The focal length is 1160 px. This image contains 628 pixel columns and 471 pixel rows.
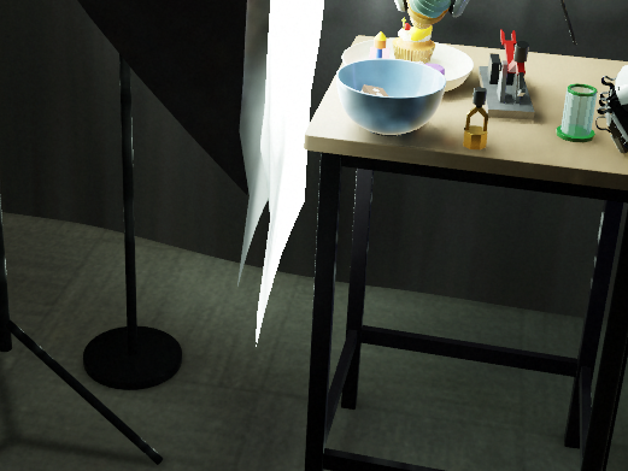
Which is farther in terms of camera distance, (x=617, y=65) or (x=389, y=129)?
(x=617, y=65)

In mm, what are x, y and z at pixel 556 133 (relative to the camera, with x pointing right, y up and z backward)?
(331, 141, -1604)

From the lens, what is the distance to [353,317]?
2147 mm

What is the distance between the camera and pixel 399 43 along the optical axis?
69.93 inches

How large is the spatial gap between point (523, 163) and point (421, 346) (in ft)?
2.308

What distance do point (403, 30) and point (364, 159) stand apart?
0.288 metres

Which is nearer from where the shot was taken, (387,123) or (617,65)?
(387,123)

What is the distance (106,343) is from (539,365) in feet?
2.813

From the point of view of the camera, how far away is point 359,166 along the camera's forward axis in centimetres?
160.0

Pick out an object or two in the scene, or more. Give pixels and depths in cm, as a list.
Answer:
- green-rimmed container [581, 94]: 155.3 cm
- ice cream cone [426, 4]: 147.2 cm
- red-armed lever apparatus [514, 99]: 166.4 cm
- blue bowl [420, 102]: 150.8 cm

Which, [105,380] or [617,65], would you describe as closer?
[617,65]

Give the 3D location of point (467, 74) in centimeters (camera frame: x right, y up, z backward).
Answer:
(22.6, 23.9, -171.5)

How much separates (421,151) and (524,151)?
0.137 m

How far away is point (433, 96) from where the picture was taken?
4.980ft

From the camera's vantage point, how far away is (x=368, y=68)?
1.619 metres

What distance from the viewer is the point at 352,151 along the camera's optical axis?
5.124 ft

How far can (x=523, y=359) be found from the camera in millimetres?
2123

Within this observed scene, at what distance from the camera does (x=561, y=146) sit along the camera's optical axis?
1568 millimetres
